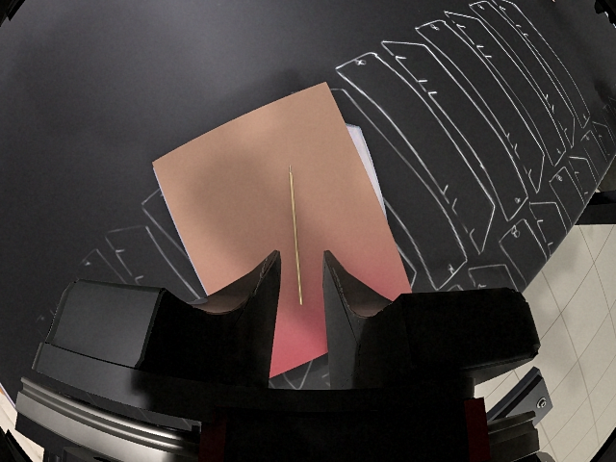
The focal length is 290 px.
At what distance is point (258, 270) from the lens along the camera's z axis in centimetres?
10.9

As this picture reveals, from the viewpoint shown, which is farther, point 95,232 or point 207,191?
point 95,232

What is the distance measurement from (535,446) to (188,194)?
9.68 inches

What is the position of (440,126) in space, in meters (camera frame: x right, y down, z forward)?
(0.133, -0.105, 0.263)

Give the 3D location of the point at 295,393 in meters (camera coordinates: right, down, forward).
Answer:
(-0.001, 0.016, 0.026)

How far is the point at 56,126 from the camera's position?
24.4 centimetres

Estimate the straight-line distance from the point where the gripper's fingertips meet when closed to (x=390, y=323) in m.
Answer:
0.11

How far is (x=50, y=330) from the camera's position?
1.16 inches

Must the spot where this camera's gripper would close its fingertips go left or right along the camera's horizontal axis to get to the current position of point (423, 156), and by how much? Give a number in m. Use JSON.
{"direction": "right", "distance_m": 0.115}

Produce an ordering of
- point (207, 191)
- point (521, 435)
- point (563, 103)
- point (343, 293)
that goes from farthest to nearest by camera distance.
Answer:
point (563, 103) → point (207, 191) → point (343, 293) → point (521, 435)

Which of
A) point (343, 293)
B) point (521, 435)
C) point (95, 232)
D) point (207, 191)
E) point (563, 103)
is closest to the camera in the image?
point (521, 435)

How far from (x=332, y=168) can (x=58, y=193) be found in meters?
0.30

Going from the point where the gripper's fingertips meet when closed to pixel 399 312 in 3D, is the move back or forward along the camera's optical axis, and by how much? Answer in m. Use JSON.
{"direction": "back", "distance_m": 0.110}

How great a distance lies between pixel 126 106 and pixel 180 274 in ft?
0.61

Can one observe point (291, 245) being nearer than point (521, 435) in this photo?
No

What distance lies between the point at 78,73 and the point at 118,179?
168 millimetres

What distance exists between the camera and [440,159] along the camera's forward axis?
0.863 feet

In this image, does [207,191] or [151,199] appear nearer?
[207,191]

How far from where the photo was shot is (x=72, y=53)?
0.800 ft

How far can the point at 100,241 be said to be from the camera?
24.8 centimetres

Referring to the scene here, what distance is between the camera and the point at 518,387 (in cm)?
25.6

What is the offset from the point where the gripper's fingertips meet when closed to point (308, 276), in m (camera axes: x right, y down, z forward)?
(0.004, 0.028, 0.087)

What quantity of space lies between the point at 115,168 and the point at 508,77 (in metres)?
0.46

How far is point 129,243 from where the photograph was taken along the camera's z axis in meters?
0.25

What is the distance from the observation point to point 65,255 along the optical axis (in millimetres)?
246

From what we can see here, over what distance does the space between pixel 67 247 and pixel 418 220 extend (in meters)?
0.37

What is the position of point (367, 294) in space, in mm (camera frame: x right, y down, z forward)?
(18, 19, 85)
